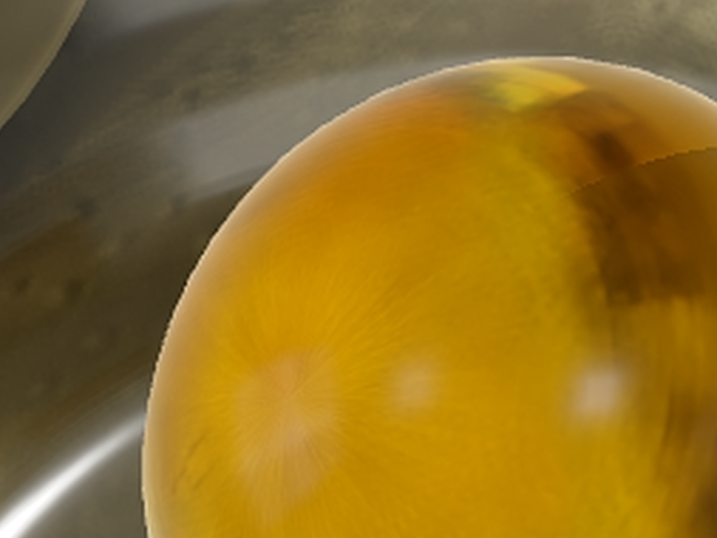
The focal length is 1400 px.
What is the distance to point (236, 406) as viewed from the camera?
128mm

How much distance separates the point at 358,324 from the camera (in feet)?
0.40

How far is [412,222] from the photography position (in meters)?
0.12

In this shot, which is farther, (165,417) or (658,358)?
(165,417)

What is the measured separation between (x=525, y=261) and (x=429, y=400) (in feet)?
0.05

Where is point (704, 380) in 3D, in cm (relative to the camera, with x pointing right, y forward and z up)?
(2.9, 11.7, -1.0)

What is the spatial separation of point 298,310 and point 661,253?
0.03m

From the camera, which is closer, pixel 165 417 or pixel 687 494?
pixel 687 494

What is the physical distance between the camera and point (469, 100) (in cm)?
13.2

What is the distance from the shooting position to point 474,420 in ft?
0.38

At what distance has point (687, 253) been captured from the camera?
4.70 inches

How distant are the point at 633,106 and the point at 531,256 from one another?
0.02 meters

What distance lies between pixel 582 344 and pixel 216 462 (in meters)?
0.04

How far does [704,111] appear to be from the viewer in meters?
0.13

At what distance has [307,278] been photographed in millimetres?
126

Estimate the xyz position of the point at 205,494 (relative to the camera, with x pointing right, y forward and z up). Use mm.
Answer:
(-14, 130, -21)
